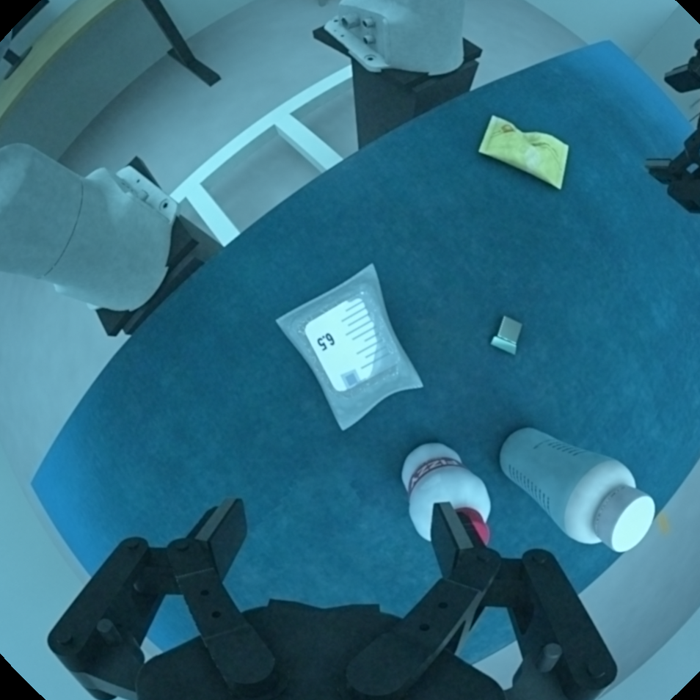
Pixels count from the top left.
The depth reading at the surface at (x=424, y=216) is 0.326 m.
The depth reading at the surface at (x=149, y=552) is 0.082 m.
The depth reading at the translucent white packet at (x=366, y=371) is 0.292 m.
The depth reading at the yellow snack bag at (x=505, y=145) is 0.299 m.
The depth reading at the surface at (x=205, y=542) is 0.094 m.
